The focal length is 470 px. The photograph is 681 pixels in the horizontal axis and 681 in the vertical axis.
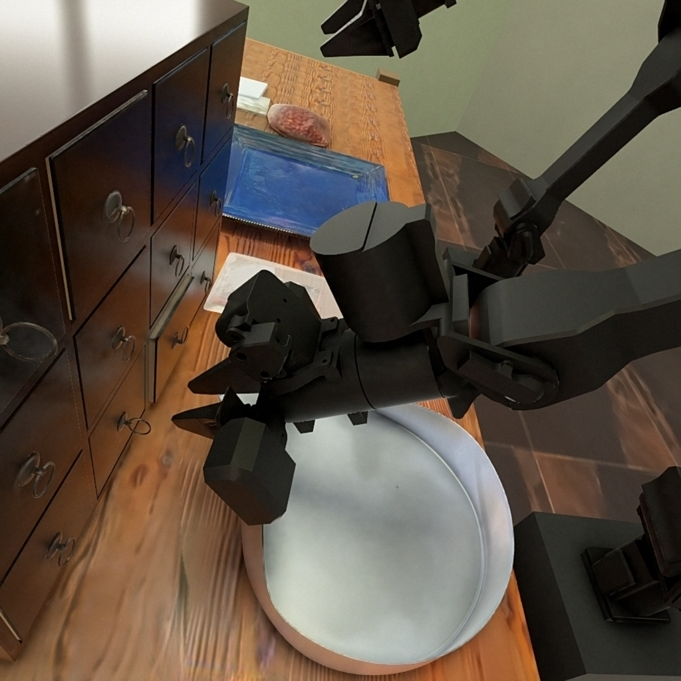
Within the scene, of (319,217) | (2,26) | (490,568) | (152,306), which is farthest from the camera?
(319,217)

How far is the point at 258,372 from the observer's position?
0.899 feet

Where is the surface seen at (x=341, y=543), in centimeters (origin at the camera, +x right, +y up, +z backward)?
(0.1, -17.4, -40.6)

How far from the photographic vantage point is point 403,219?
0.24 m

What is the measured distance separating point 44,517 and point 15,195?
19.6 cm

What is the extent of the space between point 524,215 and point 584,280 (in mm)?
448

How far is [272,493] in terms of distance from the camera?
278 millimetres

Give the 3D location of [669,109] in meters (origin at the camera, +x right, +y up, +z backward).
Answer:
(0.405, 0.284, -0.581)

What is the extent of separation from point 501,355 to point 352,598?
0.816 ft

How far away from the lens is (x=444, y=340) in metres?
0.25

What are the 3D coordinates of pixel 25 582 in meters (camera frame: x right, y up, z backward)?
(-0.181, -0.140, -0.272)

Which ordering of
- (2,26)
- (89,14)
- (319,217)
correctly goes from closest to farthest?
1. (2,26)
2. (89,14)
3. (319,217)

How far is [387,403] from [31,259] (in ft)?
0.67

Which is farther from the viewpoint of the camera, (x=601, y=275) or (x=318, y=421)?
(x=318, y=421)

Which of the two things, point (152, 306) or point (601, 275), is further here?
point (152, 306)

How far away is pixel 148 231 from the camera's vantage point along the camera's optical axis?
30.5cm

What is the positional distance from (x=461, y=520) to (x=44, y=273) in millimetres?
406

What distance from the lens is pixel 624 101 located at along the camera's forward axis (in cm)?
60.2

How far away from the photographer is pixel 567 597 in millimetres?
434

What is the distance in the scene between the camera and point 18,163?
0.16 m

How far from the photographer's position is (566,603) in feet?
1.41

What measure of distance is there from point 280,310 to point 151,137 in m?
0.12
